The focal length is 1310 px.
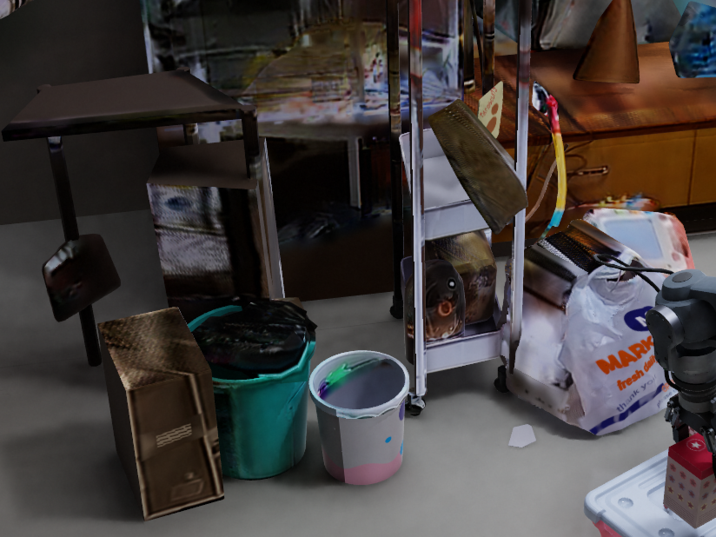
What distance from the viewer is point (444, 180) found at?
2.535 metres

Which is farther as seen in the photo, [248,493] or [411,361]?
[411,361]

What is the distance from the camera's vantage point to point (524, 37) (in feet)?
7.120

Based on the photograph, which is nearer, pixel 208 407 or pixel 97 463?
pixel 208 407

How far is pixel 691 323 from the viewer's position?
1.677 meters

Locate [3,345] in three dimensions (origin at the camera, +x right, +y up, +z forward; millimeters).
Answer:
(-758, -164, 2801)

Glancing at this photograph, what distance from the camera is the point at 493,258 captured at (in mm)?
2560

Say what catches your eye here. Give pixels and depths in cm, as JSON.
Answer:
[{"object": "small polka dot bucket", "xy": [377, 391], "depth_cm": 244.1}, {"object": "narrow carton", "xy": [171, 416], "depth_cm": 222.1}, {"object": "red star-patterned box", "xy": [699, 497], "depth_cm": 186.5}, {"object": "white trolley", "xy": [454, 238], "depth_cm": 262.3}]

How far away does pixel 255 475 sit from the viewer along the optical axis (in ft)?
7.826

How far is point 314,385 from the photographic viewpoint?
2.351 metres

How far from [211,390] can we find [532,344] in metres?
0.627

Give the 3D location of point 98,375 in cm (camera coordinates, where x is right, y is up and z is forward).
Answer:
(-53.2, -22.0, 269.2)

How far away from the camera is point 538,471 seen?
7.811 ft

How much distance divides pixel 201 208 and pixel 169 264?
0.145 meters

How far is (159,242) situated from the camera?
94.98 inches

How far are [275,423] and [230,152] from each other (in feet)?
1.698

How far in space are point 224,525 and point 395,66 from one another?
0.921 m

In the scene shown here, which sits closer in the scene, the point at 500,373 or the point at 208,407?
the point at 208,407
